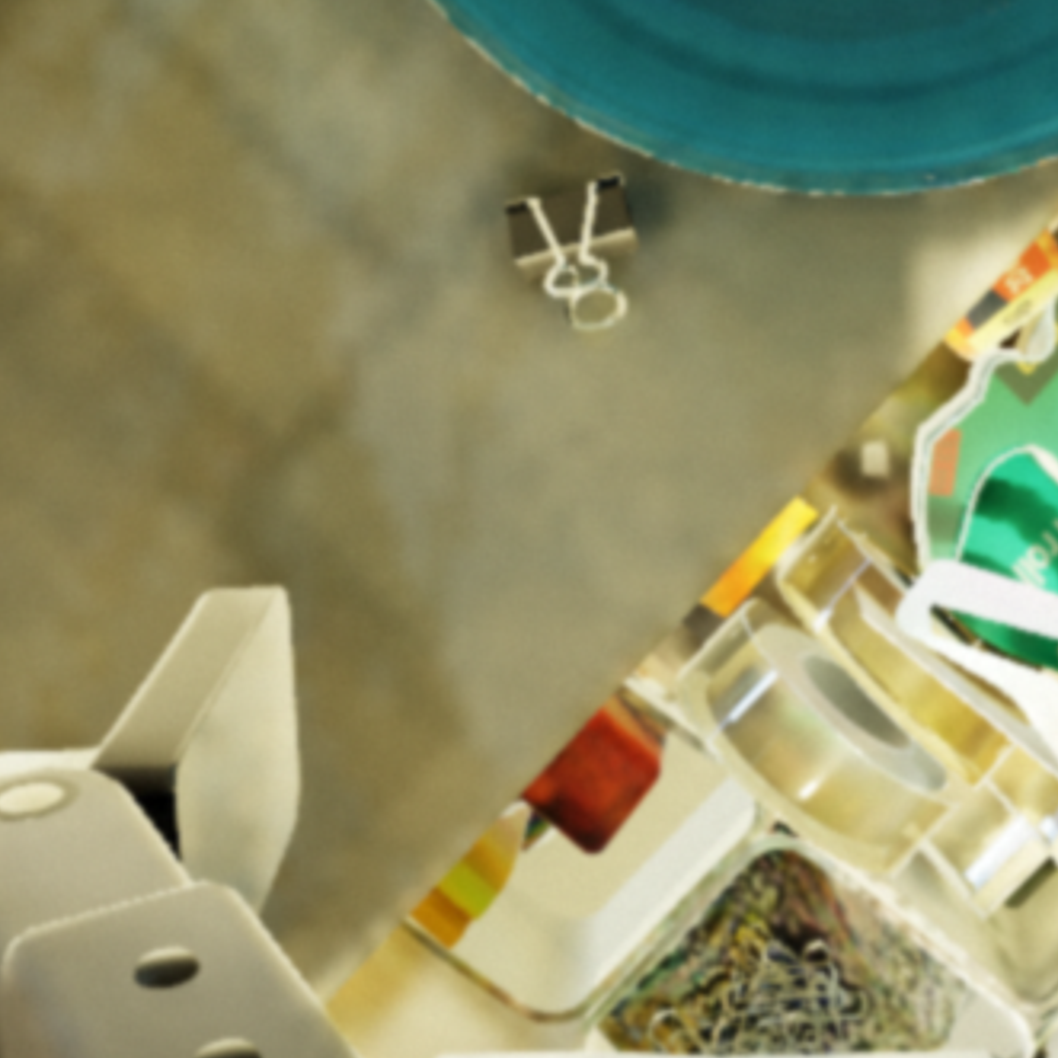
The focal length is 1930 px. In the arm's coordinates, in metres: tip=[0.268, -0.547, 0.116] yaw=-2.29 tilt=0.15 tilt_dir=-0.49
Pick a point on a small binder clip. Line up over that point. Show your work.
Small binder clip: pixel (564, 222)
Spot straight below the gripper: (722, 503)
Gap right in the image ≈ -0.020 m
Gap up in the image ≈ 0.036 m
Image right, in the arm's axes = (cos(yaw), sin(yaw)) = (cos(-2.29), sin(-2.29)) = (-0.659, -0.752)
Image up, in the arm's axes = (-sin(yaw), cos(yaw)) = (0.752, -0.659)
Move = gap right × image right + gap up × image up = -0.020 × (-0.659, -0.752) + 0.036 × (0.752, -0.659) = (0.040, -0.009) m
New position = tip + move = (0.268, -0.547) + (0.040, -0.009) = (0.308, -0.556) m
Distance to move = √(0.040² + (-0.009)²) = 0.041 m
Lined up before the move (within 0.02 m)? 0.041 ≥ 0.02, so no
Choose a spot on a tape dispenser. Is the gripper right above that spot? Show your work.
Tape dispenser: pixel (899, 666)
Spot straight below the gripper: (722, 503)
Gap right in the image ≈ 0.034 m
Gap up in the image ≈ -0.060 m
Image right, in the arm's axes = (cos(yaw), sin(yaw)) = (cos(-2.29), sin(-2.29)) = (-0.659, -0.752)
Image up, in the arm's axes = (-sin(yaw), cos(yaw)) = (0.752, -0.659)
Move = gap right × image right + gap up × image up = 0.034 × (-0.659, -0.752) + (-0.060) × (0.752, -0.659) = (-0.068, 0.014) m
New position = tip + move = (0.268, -0.547) + (-0.068, 0.014) = (0.200, -0.533) m
Distance to move = √((-0.068)² + 0.014²) = 0.069 m
Lined up (within 0.02 m)? 0.069 ≥ 0.02, so no
